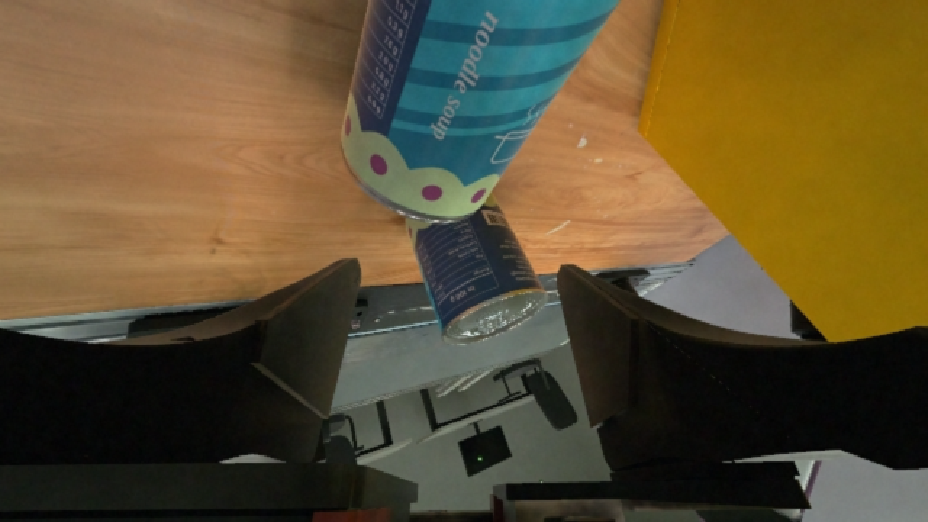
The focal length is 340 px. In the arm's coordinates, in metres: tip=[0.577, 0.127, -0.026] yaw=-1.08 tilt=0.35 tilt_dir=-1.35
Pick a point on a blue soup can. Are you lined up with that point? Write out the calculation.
Blue soup can: pixel (470, 282)
Where the gripper would land: (436, 204)
Gap right in the picture ≈ 0.015 m
Gap up in the picture ≈ -0.080 m
Picture right, in the arm's axes = (cos(yaw), sin(yaw)) = (cos(-1.08), sin(-1.08)) = (0.471, -0.882)
Picture up, in the arm's axes = (-sin(yaw), cos(yaw)) = (0.882, 0.471)
Move = gap right * picture right + gap up * picture up = 0.015 * (0.471, -0.882) + (-0.080) * (0.882, 0.471) = (-0.063, -0.051) m
New position = tip + move = (0.577, 0.127) + (-0.063, -0.051) = (0.514, 0.076) m
Distance to move = sqrt((-0.063)^2 + (-0.051)^2) = 0.081 m
Lined up (within 0.02 m)? 0.081 >= 0.02, so no
